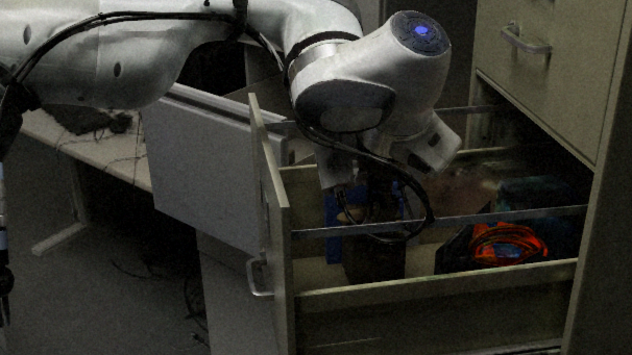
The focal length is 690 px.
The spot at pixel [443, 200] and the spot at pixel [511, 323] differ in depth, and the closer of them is the spot at pixel [511, 323].
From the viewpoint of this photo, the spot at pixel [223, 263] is 65.6 inches away.
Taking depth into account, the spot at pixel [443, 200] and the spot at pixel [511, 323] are 12.6 inches apart.
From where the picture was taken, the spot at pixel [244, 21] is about 30.5 inches away.
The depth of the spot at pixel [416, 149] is 32.8 inches.
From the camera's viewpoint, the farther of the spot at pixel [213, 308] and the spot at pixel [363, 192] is the spot at pixel [213, 308].
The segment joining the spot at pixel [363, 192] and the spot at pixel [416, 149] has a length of 10.3 inches.
